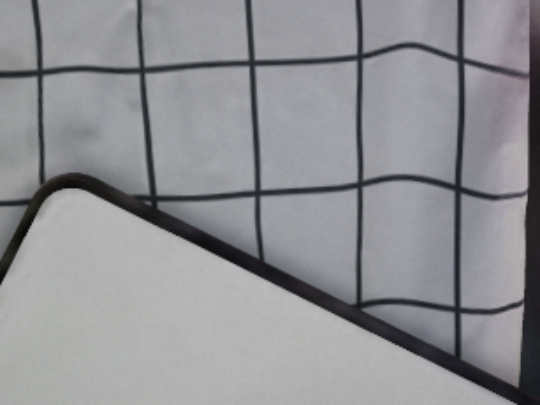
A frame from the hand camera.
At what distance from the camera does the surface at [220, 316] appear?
17.8in
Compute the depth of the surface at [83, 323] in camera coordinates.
17.8in
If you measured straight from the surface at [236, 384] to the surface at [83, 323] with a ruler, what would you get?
2.4in
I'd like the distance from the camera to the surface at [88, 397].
18.3in
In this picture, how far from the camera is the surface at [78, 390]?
18.2in
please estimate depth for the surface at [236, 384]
18.2in
